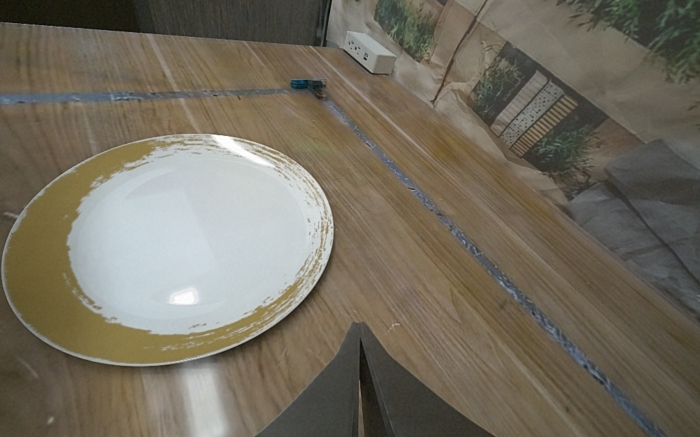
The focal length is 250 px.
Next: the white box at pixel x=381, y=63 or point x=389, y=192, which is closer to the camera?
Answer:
point x=389, y=192
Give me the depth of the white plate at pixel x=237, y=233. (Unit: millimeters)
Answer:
258 mm
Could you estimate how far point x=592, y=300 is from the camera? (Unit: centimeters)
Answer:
34.3 cm
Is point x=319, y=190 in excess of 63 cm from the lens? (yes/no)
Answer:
no
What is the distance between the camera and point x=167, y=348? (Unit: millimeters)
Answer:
177 mm
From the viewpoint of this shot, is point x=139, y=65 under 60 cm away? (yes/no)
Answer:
yes
